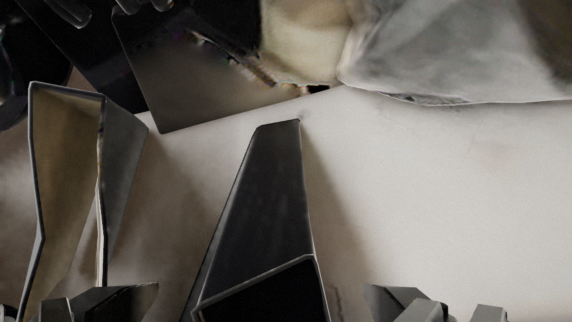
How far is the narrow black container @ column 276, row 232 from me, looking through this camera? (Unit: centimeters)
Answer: Approximately 18.5 centimeters
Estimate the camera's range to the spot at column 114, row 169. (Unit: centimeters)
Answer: Approximately 29.4 centimeters
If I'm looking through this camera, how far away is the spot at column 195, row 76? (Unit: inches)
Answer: Approximately 15.6 inches
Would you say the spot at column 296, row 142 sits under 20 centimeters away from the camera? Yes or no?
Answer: No
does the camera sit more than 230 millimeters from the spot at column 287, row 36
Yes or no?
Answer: Yes
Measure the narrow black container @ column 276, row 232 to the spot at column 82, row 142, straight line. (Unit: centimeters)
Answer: Approximately 23.6 centimeters
